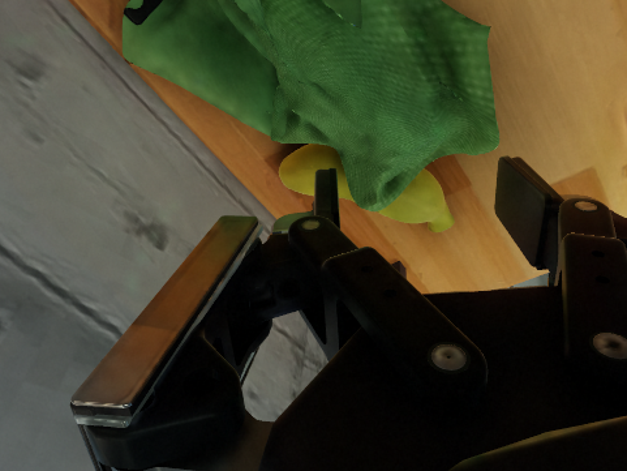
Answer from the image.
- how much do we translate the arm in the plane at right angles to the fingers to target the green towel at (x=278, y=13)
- Depth aside, aligning with the green towel needs a move of 4.9 cm to the left and 5.2 cm up.
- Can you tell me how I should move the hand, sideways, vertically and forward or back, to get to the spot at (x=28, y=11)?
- The arm brings its fingertips to the spot at (x=28, y=11) by translating the gripper 15.0 cm to the left, 5.3 cm up and 5.7 cm forward.
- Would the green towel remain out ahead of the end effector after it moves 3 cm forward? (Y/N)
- Y.
